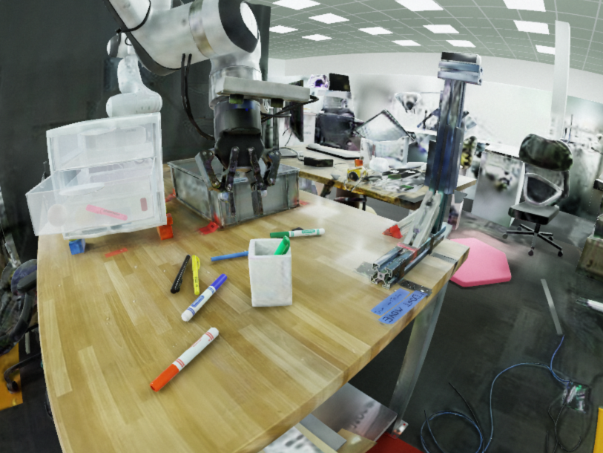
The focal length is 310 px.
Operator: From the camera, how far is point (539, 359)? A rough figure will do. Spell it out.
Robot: one hundred sixteen centimetres
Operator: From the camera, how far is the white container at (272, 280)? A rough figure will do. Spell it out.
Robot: forty-nine centimetres
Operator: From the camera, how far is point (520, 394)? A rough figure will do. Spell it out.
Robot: one hundred centimetres
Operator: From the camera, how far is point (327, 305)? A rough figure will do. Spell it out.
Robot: fifty-two centimetres
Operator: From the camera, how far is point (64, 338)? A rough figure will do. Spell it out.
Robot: thirty-nine centimetres
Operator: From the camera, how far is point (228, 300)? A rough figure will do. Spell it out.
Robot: fifty-three centimetres
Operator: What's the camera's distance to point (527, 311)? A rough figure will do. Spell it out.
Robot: one hundred fifty-three centimetres
